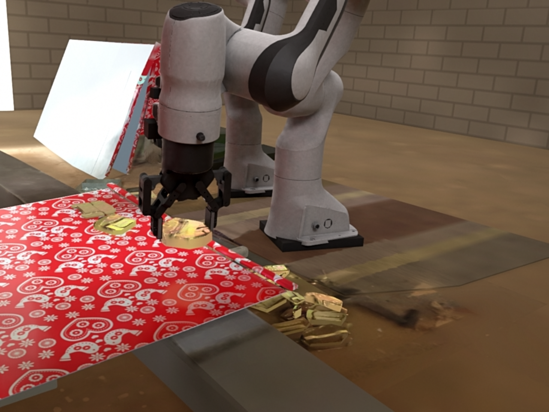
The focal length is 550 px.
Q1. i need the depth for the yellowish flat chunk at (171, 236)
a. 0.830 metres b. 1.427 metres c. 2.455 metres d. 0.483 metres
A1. a

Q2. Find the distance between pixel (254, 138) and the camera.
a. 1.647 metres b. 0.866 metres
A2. a

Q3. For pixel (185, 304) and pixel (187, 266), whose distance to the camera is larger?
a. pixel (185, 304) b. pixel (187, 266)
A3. b

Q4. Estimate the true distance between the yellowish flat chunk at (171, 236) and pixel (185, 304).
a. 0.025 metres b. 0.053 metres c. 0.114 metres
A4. c

